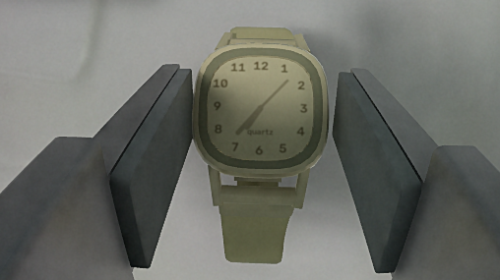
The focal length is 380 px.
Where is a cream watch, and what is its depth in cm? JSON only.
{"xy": [286, 120], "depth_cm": 9.1}
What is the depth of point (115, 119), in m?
0.06
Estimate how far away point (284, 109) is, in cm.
9.1
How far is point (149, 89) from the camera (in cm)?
7.4
